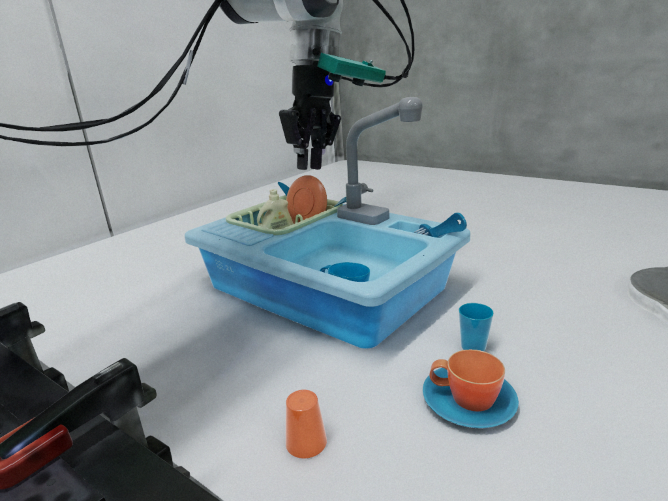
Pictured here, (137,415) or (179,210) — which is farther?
(179,210)

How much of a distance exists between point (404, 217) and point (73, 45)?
0.752 metres

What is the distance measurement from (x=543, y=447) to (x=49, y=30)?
1.067 meters

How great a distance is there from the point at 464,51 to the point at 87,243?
112.9 cm

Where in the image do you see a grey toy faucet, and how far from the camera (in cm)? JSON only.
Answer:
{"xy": [405, 108], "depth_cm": 64.3}

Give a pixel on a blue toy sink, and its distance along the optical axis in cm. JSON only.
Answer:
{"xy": [363, 243], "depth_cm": 75.3}

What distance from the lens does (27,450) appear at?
283mm

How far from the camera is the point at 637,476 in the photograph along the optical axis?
1.313ft

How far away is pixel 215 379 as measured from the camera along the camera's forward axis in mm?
558

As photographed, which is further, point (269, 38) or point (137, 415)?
point (269, 38)

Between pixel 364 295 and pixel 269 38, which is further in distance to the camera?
pixel 269 38

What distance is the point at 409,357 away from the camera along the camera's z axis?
22.71 inches

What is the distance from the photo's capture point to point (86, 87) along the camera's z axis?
960 mm

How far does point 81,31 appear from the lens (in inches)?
36.69

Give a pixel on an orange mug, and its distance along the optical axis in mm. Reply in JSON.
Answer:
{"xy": [471, 390], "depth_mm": 459}

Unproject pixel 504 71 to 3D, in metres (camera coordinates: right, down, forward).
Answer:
(0.477, -0.500, 1.282)

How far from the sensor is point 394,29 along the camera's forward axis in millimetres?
1437

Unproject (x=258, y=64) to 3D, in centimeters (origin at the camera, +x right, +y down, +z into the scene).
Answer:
(-21.5, -53.3, 131.1)

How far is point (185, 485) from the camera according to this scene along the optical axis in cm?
28.6

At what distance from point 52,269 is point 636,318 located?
100.9 centimetres
